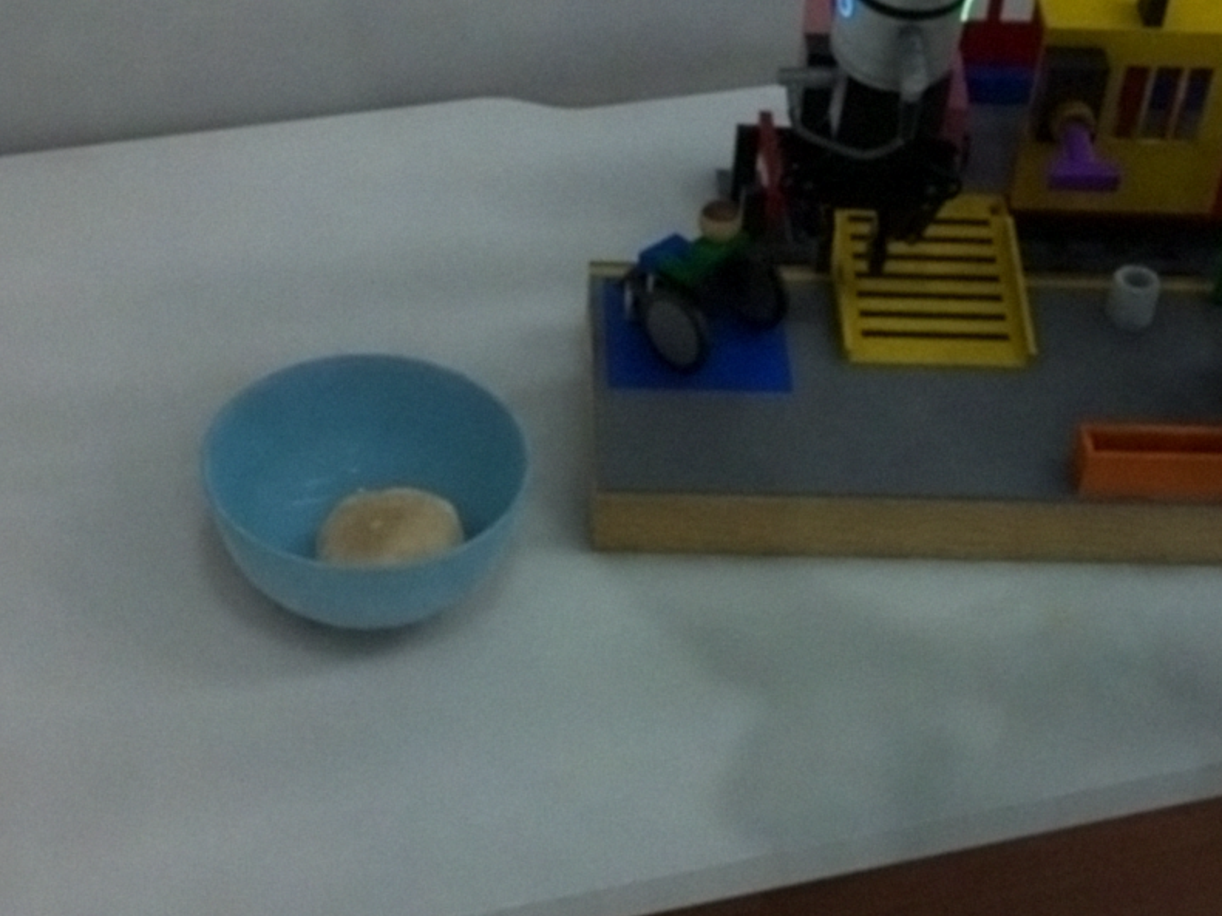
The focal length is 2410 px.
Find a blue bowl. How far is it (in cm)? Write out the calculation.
Pixel: (462, 436)
Edges: (205, 491), (526, 491)
Size in the image = 526 - 205 = 321 px
Physical size ~ 14.7 cm
Distance from the camera = focal length * physical size / size in the image = 2410 * 14.7 / 321 = 110.4 cm
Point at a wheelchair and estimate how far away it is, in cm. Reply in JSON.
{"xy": [674, 289], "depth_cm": 117.0}
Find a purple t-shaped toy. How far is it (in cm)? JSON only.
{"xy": [1059, 176], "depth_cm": 118.8}
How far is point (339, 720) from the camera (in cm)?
107.7
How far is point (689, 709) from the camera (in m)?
1.09
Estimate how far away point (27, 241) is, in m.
1.33
